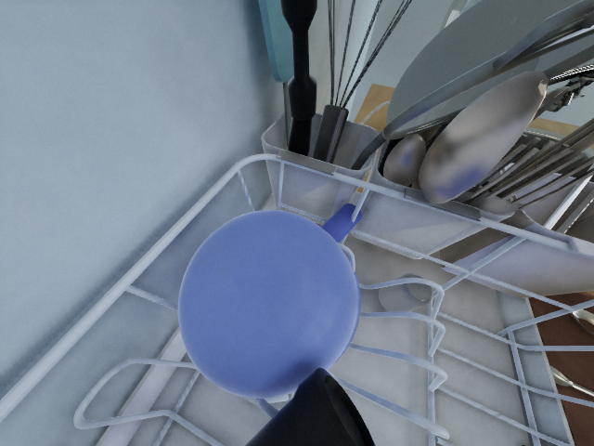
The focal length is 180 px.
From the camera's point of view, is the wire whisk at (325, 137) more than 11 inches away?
No.
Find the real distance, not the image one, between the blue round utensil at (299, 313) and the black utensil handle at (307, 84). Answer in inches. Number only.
4.8
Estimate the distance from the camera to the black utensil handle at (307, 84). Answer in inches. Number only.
4.1
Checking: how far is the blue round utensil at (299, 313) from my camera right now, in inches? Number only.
3.0
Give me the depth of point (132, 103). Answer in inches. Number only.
3.0
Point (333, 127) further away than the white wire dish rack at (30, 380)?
Yes.
